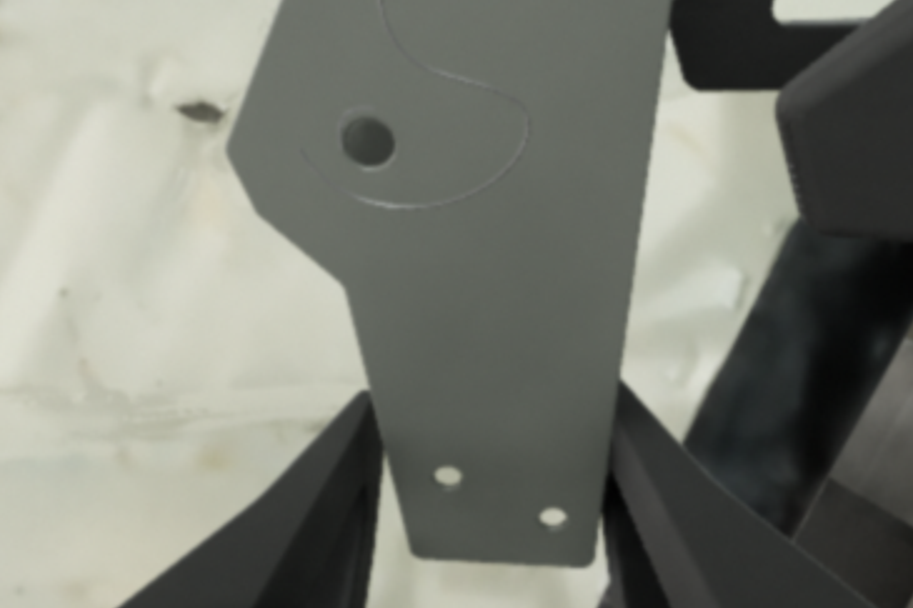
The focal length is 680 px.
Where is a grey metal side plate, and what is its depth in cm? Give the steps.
Location: (509, 221)
Edge pixels: (242, 185), (637, 240)
Span in pixels = √((637 − 242)² + (240 − 185)²) = 399 px
Real span ≈ 4.7 cm
Distance from the camera = focal length × real span / span in pixels = 680 × 4.7 / 399 = 8.0 cm
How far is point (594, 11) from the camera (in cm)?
7.0
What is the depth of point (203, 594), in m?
0.063
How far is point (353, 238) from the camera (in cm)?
8.2
